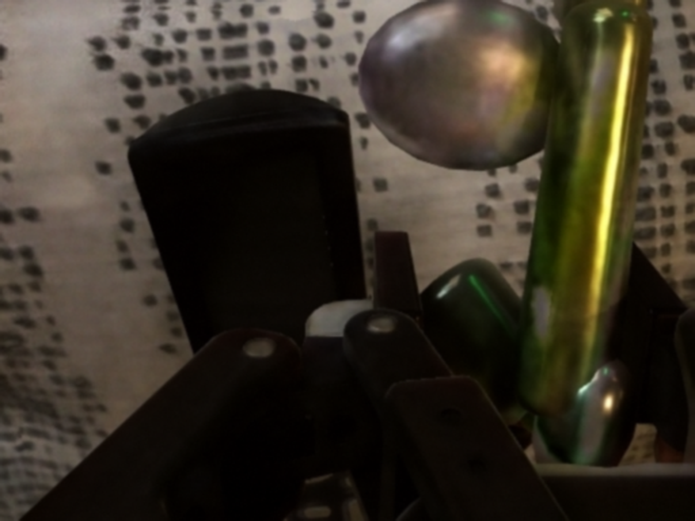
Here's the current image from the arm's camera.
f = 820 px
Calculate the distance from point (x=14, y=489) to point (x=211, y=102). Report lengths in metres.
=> My estimate is 0.21 metres.
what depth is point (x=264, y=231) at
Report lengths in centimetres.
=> It's roughly 24 centimetres from the lens.
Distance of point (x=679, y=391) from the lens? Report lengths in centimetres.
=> 12 centimetres, roughly.
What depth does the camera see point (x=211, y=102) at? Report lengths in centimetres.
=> Around 23 centimetres.
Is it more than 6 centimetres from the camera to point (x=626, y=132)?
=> yes
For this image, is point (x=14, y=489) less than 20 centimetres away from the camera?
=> no
